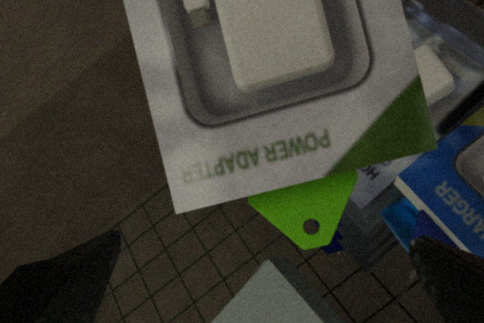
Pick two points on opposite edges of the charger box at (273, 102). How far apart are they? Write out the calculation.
Physical span: about 9.1 cm
Edge pixels: (155, 131), (417, 67)
Span in pixels = sqrt((417 - 155)^2 + (131 - 67)^2) = 270 px
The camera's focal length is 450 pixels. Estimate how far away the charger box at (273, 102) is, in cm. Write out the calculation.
Distance = focal length * physical span / span in pixels = 450 * 9.1 / 270 = 15.2 cm
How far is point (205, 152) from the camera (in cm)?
15.9
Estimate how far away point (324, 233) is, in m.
0.167
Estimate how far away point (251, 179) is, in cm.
15.6
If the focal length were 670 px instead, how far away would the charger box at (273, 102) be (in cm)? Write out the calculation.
Distance = focal length * physical span / span in pixels = 670 * 9.1 / 270 = 22.6 cm
